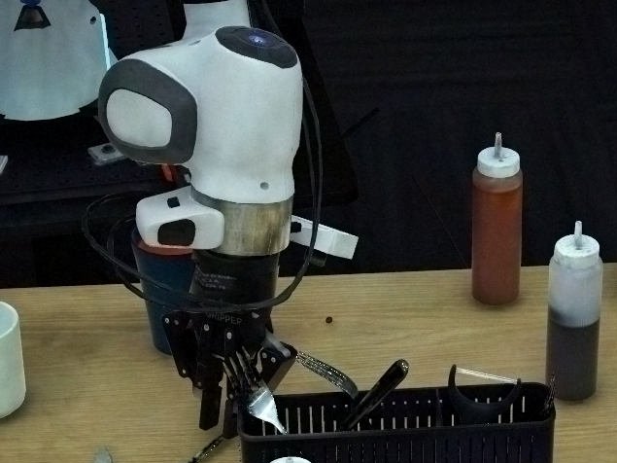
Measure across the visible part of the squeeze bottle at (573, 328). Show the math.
Physical span ~ 4.7 cm
Edges: (547, 327), (599, 329)
Span in pixels = sqrt((599 - 547)**2 + (329 - 327)**2) = 52 px
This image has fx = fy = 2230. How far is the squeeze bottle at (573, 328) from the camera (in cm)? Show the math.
Distance from the camera = focal length * physical span / span in pixels = 2230 * 4.7 / 52 = 201.6 cm
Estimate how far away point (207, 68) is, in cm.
183.3
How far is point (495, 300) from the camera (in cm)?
216.6
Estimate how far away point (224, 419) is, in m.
1.96
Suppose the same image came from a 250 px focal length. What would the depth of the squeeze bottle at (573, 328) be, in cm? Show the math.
Distance from the camera = focal length * physical span / span in pixels = 250 * 4.7 / 52 = 22.6 cm
